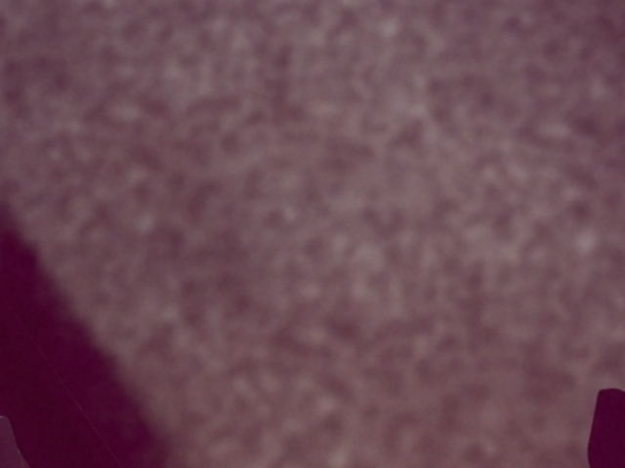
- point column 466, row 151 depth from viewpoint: 0.44 m
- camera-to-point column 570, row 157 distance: 0.44 m
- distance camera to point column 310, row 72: 0.45 m
